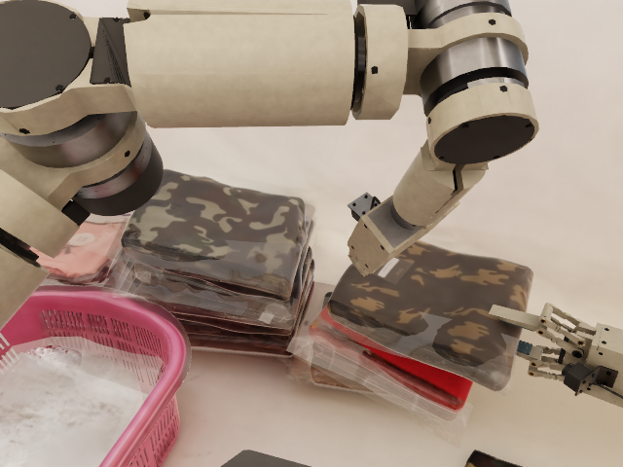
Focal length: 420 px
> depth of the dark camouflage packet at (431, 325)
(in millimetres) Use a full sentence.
The distance from the camera to the dark camouflage packet at (431, 325) is 555mm.
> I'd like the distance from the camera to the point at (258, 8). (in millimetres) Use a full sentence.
The estimated depth of the point at (258, 8) from the camera is 211mm.
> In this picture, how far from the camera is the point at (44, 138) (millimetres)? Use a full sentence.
The estimated depth of the point at (44, 138) from the camera is 241mm.
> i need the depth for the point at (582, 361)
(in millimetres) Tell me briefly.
The camera depth at the point at (582, 361) is 498mm.
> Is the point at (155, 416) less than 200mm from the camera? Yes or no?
no
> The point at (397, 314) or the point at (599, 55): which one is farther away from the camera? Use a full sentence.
Between the point at (397, 314) and the point at (599, 55), the one lying at greater depth is the point at (397, 314).
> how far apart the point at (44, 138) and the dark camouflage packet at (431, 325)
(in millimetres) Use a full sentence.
A string stretched from the point at (44, 138) to the dark camouflage packet at (431, 325) would measure 478mm.
